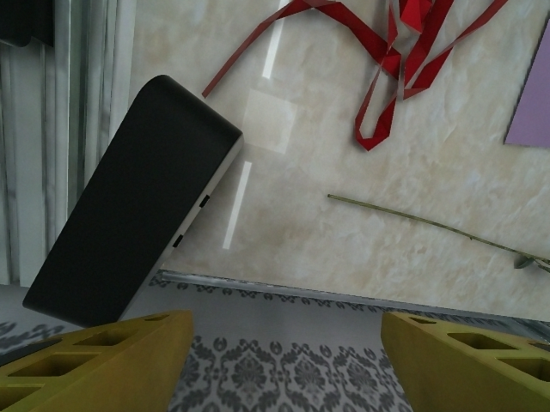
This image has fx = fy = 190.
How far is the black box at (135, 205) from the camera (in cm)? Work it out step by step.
Actual size ≈ 12.8 cm
Endpoints: (64, 320), (201, 101)
Size in the image = √((201 - 64)² + (320 - 101)²) = 258 px
Depth = focal length · actual size / size in the image = 190 · 12.8 / 258 = 9.4 cm
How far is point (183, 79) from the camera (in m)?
0.167
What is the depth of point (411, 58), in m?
0.175
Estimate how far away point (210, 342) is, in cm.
19.6
